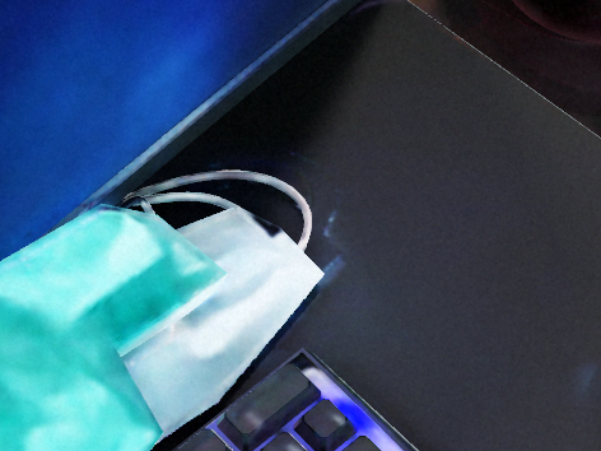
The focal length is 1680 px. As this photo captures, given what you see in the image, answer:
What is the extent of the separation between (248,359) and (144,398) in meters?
0.042

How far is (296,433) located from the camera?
1.974 ft

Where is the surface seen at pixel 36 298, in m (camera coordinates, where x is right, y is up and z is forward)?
(-0.094, -0.026, 0.596)

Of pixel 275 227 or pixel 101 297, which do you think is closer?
pixel 101 297

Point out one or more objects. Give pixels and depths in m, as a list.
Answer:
- face masks (75,297): 0.601 m
- round metal container (595,1): 1.151 m
- white face mask (242,324): 0.625 m

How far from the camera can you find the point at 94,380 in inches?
23.02

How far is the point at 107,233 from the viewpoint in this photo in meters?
0.617

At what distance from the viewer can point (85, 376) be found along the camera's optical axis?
0.585 m

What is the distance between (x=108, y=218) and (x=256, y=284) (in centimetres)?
6.1

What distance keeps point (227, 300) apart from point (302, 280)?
1.22 inches

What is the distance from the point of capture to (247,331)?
624 millimetres

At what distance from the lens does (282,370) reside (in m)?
0.604

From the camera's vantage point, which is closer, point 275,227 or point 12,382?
point 12,382

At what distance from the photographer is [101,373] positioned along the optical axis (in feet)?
1.940

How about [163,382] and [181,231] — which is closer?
[163,382]

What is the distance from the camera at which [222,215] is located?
0.657m

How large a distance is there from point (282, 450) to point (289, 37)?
0.187 m

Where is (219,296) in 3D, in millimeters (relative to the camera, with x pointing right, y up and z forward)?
(-30, -26, 629)
